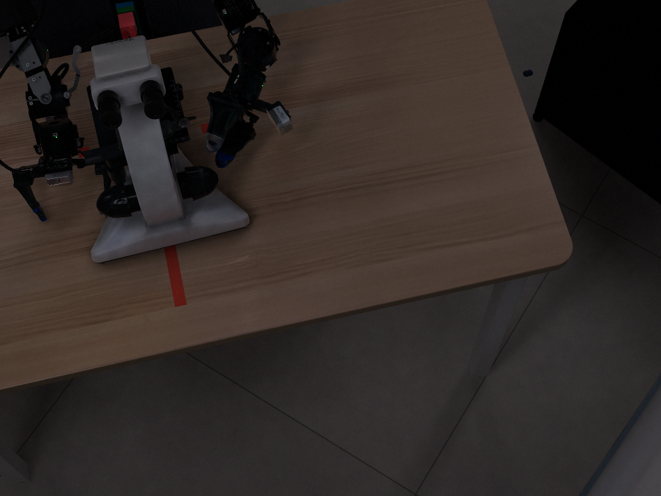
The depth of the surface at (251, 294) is 6.2 feet.
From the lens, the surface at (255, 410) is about 8.5 feet away.
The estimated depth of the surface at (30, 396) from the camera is 8.5 feet.
